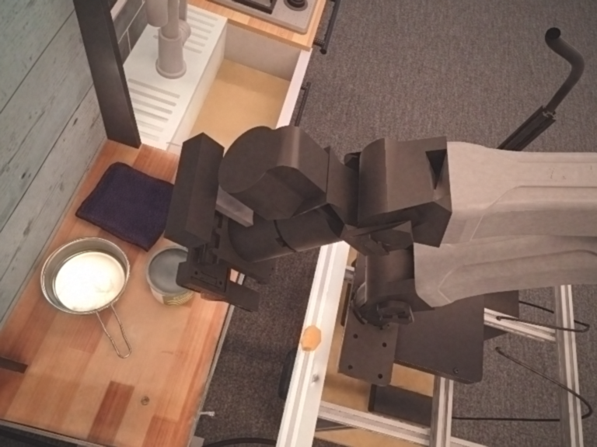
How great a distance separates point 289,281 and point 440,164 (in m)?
0.87

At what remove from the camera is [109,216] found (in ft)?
1.95

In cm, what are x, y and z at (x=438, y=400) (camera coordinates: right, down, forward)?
(18.8, 23.8, 59.7)

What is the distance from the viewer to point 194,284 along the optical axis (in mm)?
385

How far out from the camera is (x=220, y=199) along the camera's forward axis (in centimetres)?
36.5

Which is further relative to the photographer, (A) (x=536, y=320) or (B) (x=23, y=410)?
(A) (x=536, y=320)

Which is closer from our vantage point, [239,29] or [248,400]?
[239,29]

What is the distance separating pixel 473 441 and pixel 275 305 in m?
0.60

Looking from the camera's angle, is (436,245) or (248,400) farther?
(248,400)

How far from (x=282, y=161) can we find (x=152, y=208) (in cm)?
36.8

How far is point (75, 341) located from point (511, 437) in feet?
3.57

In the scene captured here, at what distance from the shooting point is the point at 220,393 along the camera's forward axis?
1.03m

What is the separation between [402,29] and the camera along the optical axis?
5.739ft

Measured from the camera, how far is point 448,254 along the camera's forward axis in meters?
0.45

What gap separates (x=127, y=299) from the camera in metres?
0.56

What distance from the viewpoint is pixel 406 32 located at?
174.5 cm

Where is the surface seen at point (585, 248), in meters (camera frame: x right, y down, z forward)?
(0.245, 0.022, 0.380)
